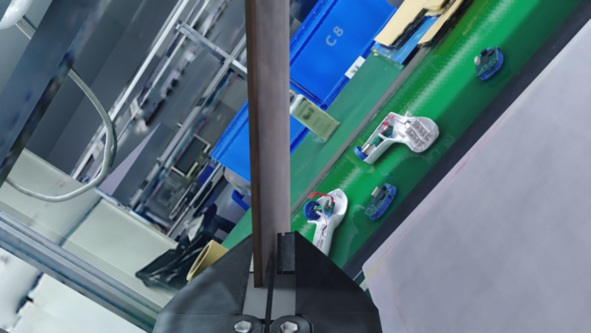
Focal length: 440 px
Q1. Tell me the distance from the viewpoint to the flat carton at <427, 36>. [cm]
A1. 72

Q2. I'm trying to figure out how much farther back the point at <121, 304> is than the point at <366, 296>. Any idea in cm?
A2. 77

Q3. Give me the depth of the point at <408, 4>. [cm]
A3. 91

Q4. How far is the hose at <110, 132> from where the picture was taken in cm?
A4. 77

